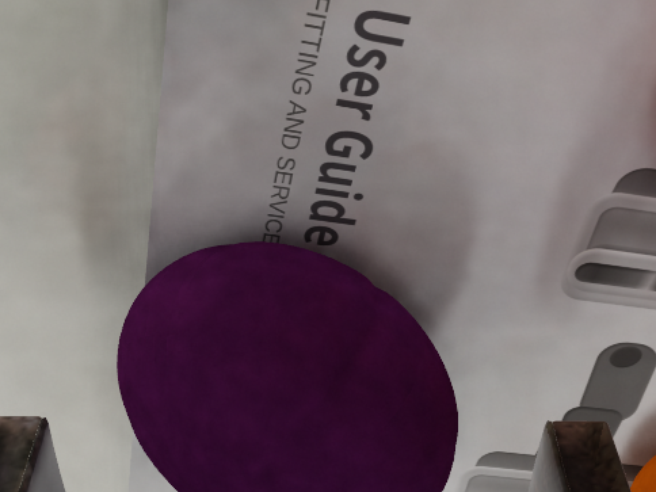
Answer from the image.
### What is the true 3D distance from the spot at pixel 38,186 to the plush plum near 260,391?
Roughly 4.7 cm.

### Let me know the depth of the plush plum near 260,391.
Roughly 9.7 cm.

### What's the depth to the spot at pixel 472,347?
Roughly 13.8 cm.

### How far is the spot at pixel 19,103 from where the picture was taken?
Roughly 11.0 cm.

